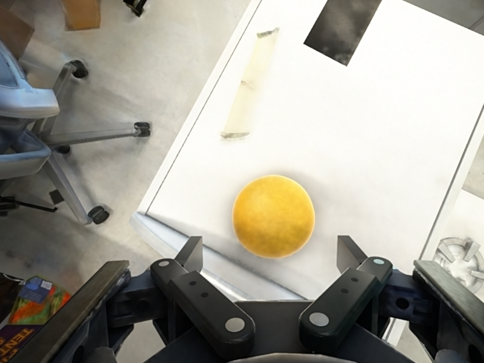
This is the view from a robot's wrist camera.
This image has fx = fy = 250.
Q: Relative to the claw's center line in the wrist camera, how far up or down is the spot at pixel (x=444, y=206)? (Unit: cm)
A: 1.0 up
Q: Align with the spot at pixel (x=221, y=134): left or right?
A: left
Q: pointing at the spot at pixel (x=176, y=193): required horizontal and vertical move
(Unit: cm)
A: 8.4 to the left; 2.1 up
Q: How far sideways must you move the gripper to be aligned with the spot at pixel (x=444, y=206)? (Unit: cm)
A: 16.0 to the right
Q: In the direction the gripper is pointing, how far off is the spot at pixel (x=444, y=206)? (Unit: cm) Number only.
A: 5.3
